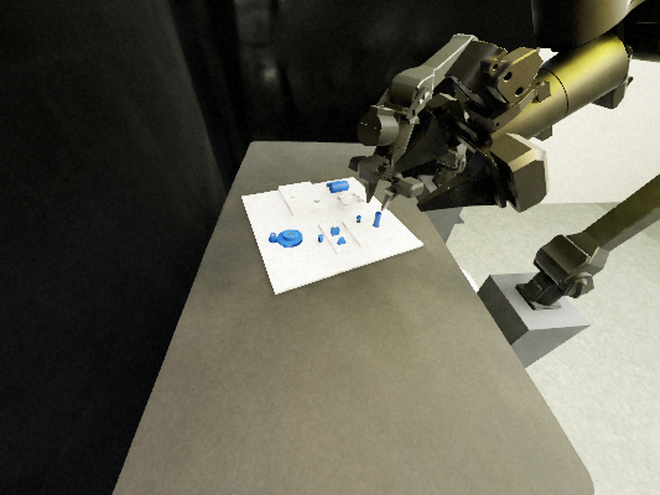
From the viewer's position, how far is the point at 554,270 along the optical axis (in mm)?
415

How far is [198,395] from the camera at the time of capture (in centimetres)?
36.2

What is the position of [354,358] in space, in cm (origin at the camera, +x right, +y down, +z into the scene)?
(4.3, 18.5, 40.2)

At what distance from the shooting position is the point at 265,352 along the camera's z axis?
409 millimetres

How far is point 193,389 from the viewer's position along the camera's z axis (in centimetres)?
36.8

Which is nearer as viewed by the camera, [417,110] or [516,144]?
[516,144]

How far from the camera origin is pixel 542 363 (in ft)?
4.085

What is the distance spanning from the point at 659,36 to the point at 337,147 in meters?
0.957

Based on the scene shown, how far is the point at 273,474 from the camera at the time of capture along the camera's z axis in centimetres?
30.0

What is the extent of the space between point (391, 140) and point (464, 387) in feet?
1.490

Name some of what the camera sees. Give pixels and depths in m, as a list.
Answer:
- white task board (312,261): 0.552 m

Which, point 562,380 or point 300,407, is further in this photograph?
point 562,380

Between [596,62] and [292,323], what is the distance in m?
0.489

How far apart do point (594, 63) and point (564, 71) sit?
21 mm

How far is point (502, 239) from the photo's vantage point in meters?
1.997

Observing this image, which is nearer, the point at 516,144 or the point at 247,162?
the point at 516,144

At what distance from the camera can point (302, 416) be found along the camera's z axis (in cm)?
34.3

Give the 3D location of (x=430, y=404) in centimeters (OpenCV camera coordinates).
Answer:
(15.2, 23.4, 35.4)
